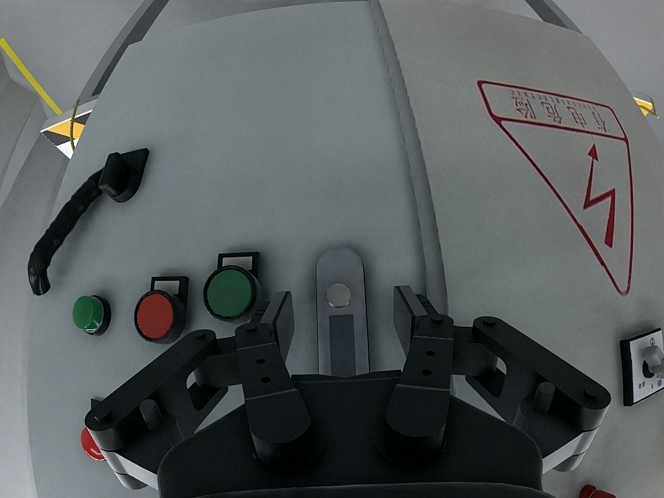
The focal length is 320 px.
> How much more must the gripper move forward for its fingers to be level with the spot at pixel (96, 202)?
Approximately 2.7 inches.
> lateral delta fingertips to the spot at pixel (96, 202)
Approximately 7.7 inches left.
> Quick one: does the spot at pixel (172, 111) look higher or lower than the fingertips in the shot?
In the shot, the spot at pixel (172, 111) appears higher than the fingertips.
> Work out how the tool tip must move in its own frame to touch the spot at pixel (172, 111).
5.7 inches left, 4.9 inches up and 4.4 inches forward in the gripper frame.
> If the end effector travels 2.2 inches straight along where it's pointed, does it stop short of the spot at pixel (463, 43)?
yes
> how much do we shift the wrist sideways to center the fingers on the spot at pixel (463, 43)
Around 4.6 inches right.
